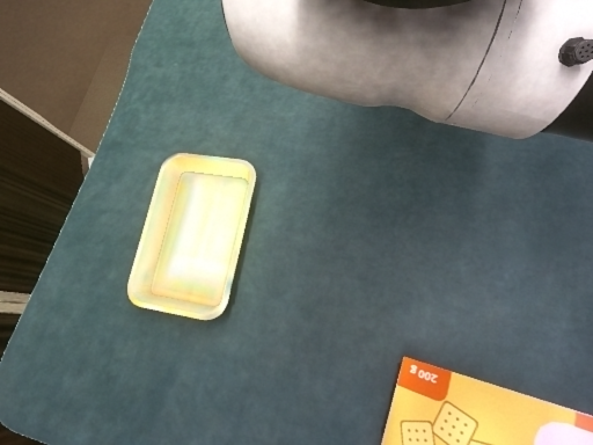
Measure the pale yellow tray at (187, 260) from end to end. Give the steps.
True size ≈ 19.1 cm
Edges: (173, 314), (209, 156)
Apparent size = √((209 - 173)² + (314 - 156)²) = 162 px
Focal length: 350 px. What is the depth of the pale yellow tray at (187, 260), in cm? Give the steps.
Depth = focal length · true size / apparent size = 350 · 19.1 / 162 = 41.3 cm
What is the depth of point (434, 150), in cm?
42.5
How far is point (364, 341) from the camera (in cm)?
37.7
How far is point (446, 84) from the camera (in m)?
0.171
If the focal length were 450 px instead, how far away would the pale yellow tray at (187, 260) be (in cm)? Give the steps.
Depth = focal length · true size / apparent size = 450 · 19.1 / 162 = 53.1 cm
